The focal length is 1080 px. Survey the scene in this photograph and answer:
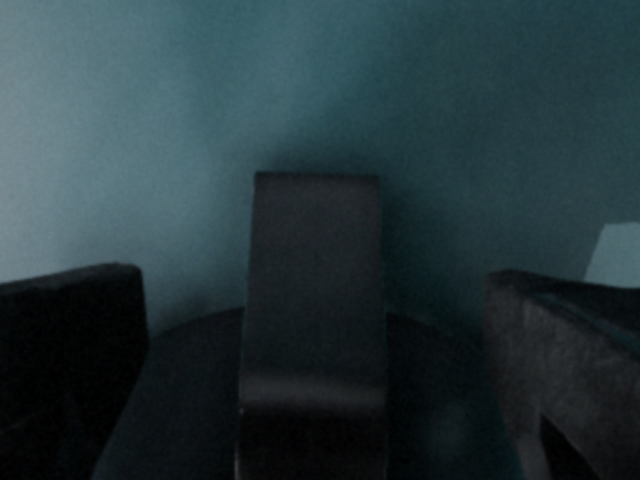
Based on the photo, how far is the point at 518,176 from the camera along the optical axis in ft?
0.464

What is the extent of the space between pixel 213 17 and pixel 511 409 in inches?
2.21

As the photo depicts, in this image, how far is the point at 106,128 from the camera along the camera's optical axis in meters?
0.137

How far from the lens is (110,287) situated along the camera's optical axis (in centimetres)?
11.7

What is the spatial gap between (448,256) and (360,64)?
35mm

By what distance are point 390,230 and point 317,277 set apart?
2.6 cm

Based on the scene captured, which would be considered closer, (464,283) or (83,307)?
(83,307)

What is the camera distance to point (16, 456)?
0.106 m

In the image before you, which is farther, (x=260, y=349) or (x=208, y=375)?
(x=208, y=375)

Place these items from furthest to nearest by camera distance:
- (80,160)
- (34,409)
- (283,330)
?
(80,160) > (283,330) > (34,409)

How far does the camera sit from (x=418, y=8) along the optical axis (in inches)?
4.91

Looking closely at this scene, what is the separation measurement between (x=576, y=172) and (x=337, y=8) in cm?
4.0

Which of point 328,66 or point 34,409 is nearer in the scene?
point 34,409

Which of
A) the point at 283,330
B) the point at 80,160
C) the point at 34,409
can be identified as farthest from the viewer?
the point at 80,160

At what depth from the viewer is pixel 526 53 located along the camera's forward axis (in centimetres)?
12.9

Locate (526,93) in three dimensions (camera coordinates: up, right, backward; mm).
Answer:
(18, 26, -133)

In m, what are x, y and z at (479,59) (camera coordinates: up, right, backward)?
(0.022, 0.019, -0.129)

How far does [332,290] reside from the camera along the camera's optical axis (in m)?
0.123

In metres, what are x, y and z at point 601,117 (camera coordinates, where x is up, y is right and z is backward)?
(0.015, 0.036, -0.135)

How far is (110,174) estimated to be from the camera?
142 millimetres

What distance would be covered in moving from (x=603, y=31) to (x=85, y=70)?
62 mm

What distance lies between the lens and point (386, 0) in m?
0.124
